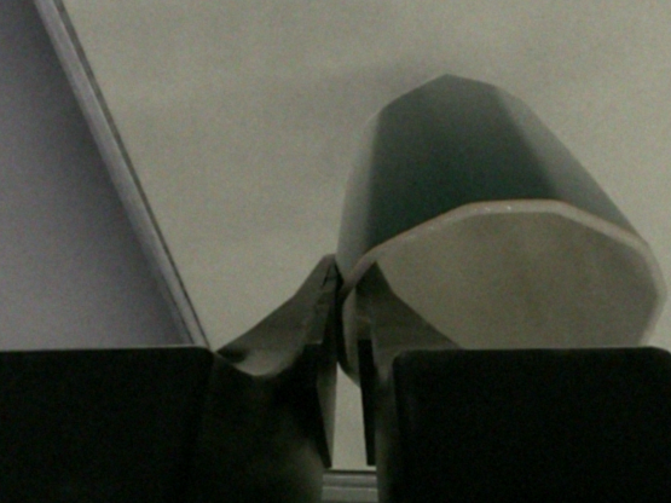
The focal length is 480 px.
> What's the camera depth reading for the surface at (270, 363)?
~6.8 centimeters
> how far is it the surface at (213, 6) to the surface at (313, 155)
~9.9 centimeters
> the surface at (474, 321) vs the surface at (80, 271), which is further away
the surface at (80, 271)
> The surface at (270, 363) is how far from the surface at (495, 247)?
~15.1 centimeters
> Quick one: depth of the surface at (313, 155)?
~29.8 centimeters
> The surface at (495, 247): less than 10 centimeters from camera? Return a boolean.
false
> What is the distance between the camera and the surface at (213, 6)?
~26.1 centimeters
